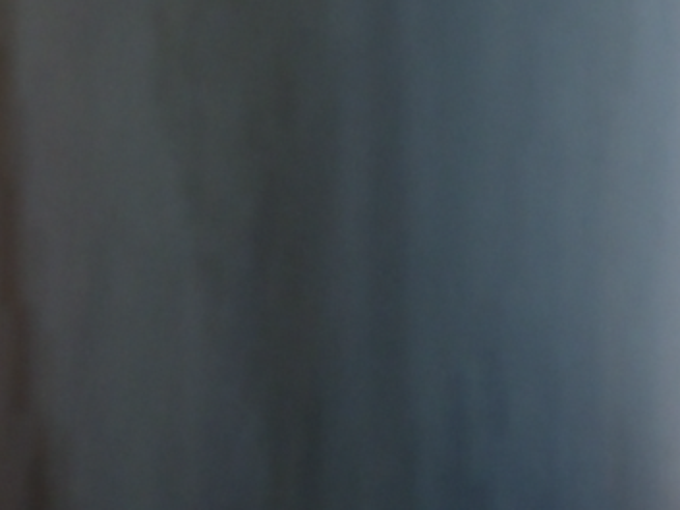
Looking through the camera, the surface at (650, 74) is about 7.7 cm away.
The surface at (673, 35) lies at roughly 7.9 cm from the camera.
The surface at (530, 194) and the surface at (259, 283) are 1.7 cm apart.
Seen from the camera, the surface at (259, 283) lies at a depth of 6.8 cm.
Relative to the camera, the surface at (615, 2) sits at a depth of 7.4 cm.
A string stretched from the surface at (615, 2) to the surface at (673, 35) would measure 0.7 cm.
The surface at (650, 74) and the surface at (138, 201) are 3.5 cm apart.
